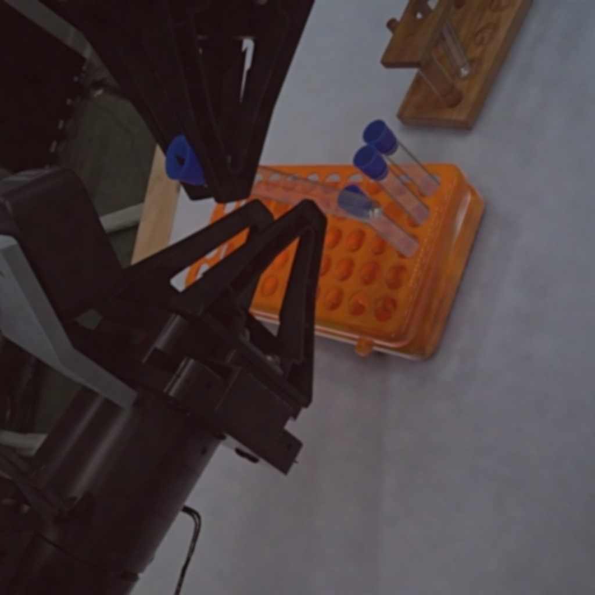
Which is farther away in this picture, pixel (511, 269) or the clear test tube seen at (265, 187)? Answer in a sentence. Between pixel (511, 269) and the clear test tube seen at (265, 187), the greater distance from the camera belongs to pixel (511, 269).
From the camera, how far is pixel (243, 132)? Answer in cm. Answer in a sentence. Relative to the camera, pixel (243, 132) sits at a depth of 22.9 centimeters.
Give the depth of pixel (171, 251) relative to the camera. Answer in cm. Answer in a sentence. Along the camera's viewing axis, pixel (171, 251) is 26.0 centimeters out.
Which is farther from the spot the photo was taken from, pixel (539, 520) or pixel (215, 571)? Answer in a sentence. In terms of distance to the camera, between pixel (539, 520) and pixel (215, 571) the larger belongs to pixel (215, 571).
